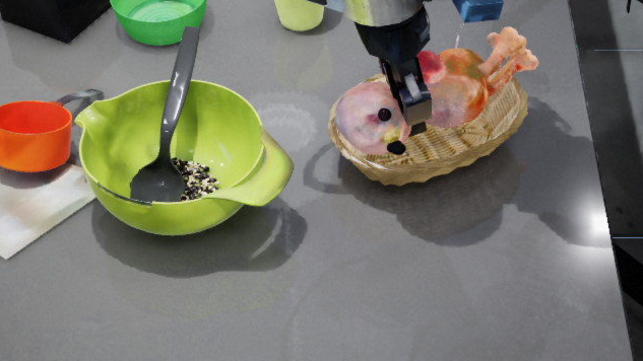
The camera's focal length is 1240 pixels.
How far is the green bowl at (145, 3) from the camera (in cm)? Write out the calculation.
Physical span ≈ 12.0 cm
Opposite edges: (110, 5), (205, 5)
Apparent span = 205 - 110 = 95 px
Depth = focal length * physical span / apparent span = 1240 * 12.0 / 95 = 156.6 cm
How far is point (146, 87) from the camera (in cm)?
132.9
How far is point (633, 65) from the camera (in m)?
2.914
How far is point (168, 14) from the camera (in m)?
1.561
